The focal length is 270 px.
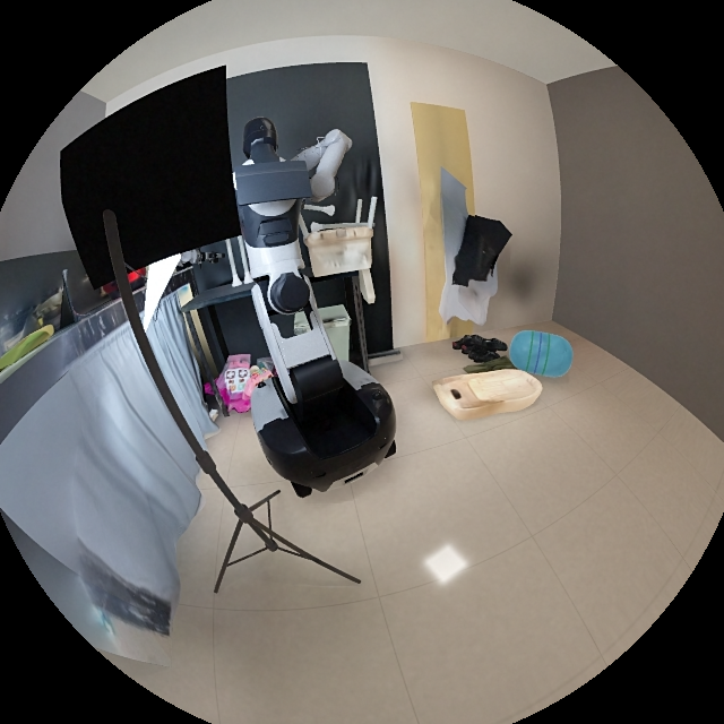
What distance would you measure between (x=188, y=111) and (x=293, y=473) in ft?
3.646

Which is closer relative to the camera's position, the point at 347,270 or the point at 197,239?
the point at 197,239

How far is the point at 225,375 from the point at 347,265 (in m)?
1.083

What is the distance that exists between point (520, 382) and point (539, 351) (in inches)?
10.44

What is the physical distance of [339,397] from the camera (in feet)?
4.346

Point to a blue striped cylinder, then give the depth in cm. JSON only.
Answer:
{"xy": [526, 358], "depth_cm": 160.2}

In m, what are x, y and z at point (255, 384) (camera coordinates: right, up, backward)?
(-0.673, -0.139, -1.606)

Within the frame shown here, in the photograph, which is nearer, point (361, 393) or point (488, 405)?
point (361, 393)

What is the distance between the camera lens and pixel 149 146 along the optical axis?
0.795ft

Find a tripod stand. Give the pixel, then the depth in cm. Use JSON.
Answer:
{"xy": [136, 203], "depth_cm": 28.3}

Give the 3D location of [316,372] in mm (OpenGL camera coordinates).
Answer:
(-171, -40, -997)

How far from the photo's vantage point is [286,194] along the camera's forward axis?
2.636 ft

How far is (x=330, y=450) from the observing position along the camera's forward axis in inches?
40.77

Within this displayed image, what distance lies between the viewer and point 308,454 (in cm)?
90.5

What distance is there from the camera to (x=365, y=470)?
1.096m

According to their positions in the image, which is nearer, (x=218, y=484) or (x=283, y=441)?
(x=218, y=484)

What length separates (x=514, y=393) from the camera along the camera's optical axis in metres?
1.452

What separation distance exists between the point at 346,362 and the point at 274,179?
96.3cm

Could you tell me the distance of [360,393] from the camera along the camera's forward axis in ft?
3.758
